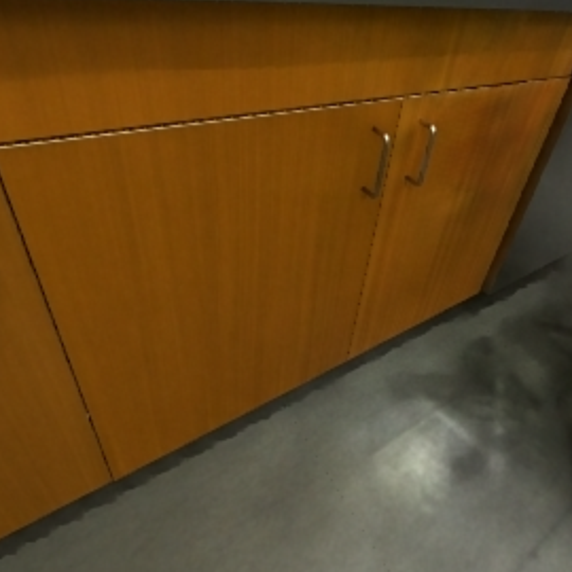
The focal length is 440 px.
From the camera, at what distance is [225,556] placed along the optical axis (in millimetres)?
824

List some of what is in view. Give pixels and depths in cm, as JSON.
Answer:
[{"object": "cabinet door", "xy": [246, 295], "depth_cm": 66.9}]

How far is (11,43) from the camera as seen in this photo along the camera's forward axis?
1.139 ft

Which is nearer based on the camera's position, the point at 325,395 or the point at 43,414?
the point at 43,414

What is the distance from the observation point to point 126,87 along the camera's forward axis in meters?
0.40

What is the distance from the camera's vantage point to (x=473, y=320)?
3.996 feet

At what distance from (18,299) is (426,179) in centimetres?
58.6

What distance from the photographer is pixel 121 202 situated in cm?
47.7

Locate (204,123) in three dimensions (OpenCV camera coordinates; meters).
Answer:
(-0.082, -0.174, 0.459)

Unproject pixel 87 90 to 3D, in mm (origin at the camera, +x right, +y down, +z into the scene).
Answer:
(-168, -174, 391)

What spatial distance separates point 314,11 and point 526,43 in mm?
416

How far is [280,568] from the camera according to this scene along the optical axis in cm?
80.9

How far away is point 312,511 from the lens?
0.87m

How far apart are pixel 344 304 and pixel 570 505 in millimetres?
621

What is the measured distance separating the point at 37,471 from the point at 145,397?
158mm

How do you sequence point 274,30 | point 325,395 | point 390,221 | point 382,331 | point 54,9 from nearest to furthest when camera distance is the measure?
point 54,9, point 274,30, point 390,221, point 382,331, point 325,395

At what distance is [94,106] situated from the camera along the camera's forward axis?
403mm

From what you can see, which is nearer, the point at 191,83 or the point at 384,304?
the point at 191,83
